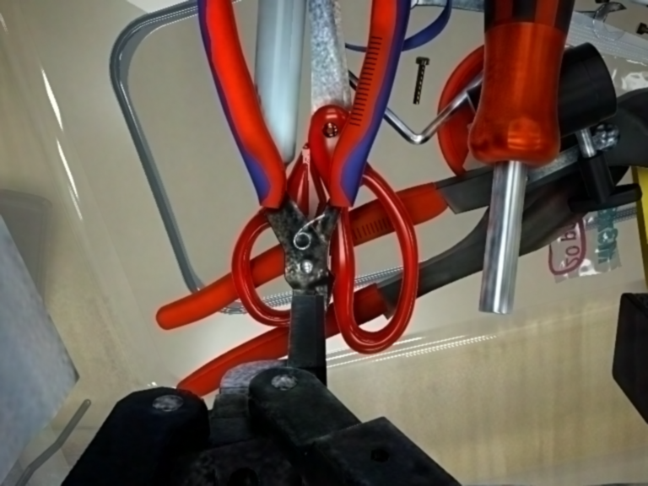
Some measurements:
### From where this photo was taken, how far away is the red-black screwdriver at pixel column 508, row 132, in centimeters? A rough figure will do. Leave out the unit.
23

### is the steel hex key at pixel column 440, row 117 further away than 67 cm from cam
No

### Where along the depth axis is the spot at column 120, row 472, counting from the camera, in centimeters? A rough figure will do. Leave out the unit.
10

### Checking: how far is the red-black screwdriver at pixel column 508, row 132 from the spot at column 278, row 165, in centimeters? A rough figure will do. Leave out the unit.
8

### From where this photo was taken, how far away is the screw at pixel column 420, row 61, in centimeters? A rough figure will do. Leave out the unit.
28

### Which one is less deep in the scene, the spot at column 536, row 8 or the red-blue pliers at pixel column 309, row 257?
spot at column 536, row 8

